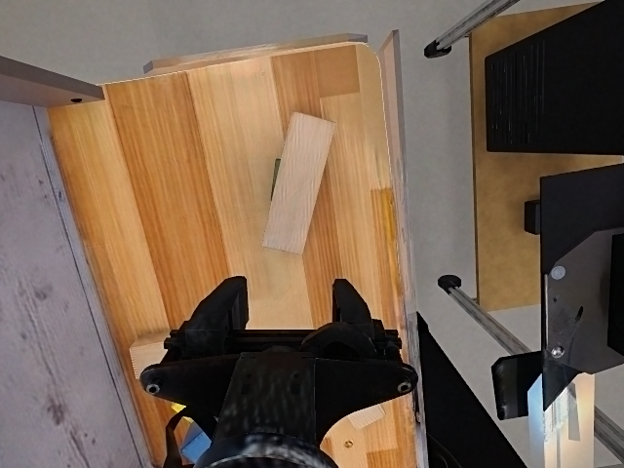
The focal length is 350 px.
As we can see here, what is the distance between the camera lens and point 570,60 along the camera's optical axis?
0.42 metres

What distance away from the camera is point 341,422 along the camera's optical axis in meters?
0.33

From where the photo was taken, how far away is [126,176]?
0.27m

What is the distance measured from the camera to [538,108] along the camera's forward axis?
1.592 ft

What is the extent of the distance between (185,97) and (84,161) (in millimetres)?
91

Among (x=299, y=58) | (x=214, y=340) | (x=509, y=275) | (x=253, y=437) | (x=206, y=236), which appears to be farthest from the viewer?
(x=509, y=275)

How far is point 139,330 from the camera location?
298 mm

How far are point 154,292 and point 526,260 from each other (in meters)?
0.69

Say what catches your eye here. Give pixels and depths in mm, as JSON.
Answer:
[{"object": "wooden plank", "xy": [289, 206], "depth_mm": 233}]

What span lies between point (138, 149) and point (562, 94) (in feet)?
1.60

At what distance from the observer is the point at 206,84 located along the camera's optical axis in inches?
10.02

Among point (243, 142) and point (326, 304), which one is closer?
point (243, 142)

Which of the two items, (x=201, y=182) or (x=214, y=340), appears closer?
(x=214, y=340)

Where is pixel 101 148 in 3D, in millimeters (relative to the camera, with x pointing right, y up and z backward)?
(-156, 63, -262)

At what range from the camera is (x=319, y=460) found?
83 millimetres

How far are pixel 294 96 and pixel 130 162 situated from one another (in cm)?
13.3

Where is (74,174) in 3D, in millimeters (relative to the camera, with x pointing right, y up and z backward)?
(-179, 45, -265)

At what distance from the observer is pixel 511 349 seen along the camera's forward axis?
1.915ft
